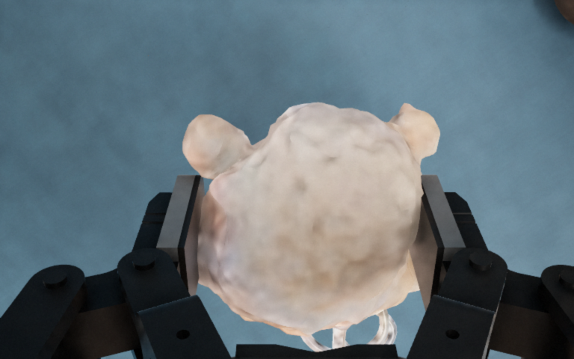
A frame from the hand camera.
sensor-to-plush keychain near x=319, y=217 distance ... 16.0cm
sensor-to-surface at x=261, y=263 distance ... 16.2cm
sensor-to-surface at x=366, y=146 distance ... 16.5cm
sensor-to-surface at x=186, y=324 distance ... 12.2cm
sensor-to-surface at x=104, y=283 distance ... 14.7cm
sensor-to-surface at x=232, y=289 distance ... 16.7cm
